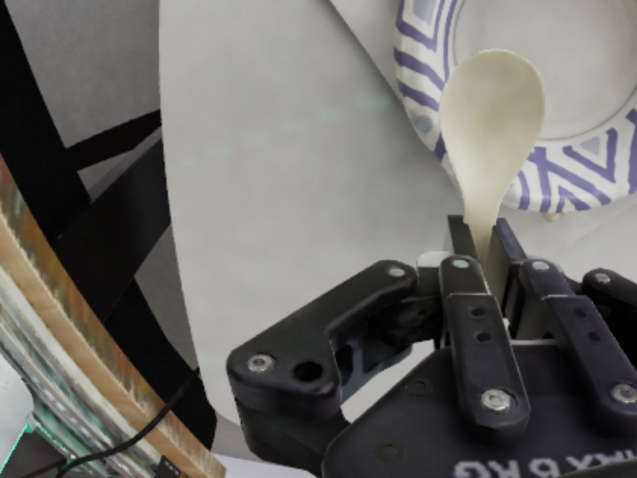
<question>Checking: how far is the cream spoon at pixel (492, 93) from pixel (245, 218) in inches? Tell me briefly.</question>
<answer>6.5 inches</answer>
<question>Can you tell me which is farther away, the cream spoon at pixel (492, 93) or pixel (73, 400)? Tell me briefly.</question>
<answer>Pixel (73, 400), by depth.</answer>
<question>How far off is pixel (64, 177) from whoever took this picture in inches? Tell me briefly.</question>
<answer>Somewhere near 16.4 inches.</answer>
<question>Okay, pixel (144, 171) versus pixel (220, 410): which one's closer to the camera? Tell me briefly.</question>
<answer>pixel (220, 410)</answer>
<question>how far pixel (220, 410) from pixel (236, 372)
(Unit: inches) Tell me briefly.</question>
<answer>Somewhere around 13.5 inches.</answer>
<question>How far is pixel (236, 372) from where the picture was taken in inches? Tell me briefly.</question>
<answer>3.3 inches.</answer>
